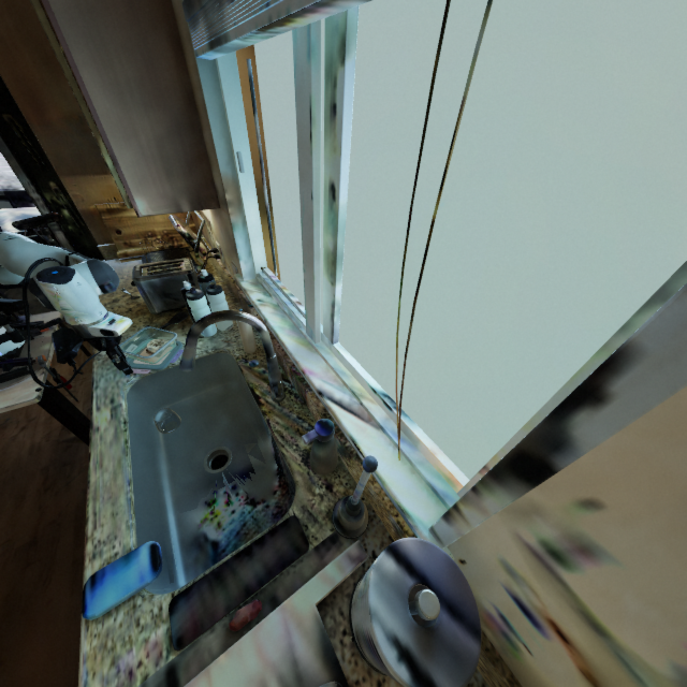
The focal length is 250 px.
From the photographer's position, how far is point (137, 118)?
2.751ft

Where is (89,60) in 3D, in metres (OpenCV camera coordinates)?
(-0.725, -0.807, 0.728)

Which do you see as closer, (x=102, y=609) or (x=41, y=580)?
(x=102, y=609)

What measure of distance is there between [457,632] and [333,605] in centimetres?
34.5

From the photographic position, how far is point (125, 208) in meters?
1.589

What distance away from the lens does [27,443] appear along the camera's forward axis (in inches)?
65.29

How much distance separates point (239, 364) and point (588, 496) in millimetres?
1063

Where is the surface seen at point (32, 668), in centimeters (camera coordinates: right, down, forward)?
(-123.4, 129.0, 101.3)

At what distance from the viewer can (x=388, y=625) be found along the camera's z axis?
1.089ft

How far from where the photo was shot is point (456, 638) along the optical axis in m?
0.327

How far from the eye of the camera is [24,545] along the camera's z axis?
4.214ft

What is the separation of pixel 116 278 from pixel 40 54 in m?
1.376

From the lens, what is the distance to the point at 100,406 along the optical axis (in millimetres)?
883

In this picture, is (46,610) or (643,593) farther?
(46,610)

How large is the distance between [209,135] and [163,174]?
0.237 m

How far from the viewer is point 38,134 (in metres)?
1.276

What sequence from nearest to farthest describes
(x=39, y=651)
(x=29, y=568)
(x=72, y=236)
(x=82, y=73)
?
(x=82, y=73)
(x=39, y=651)
(x=29, y=568)
(x=72, y=236)
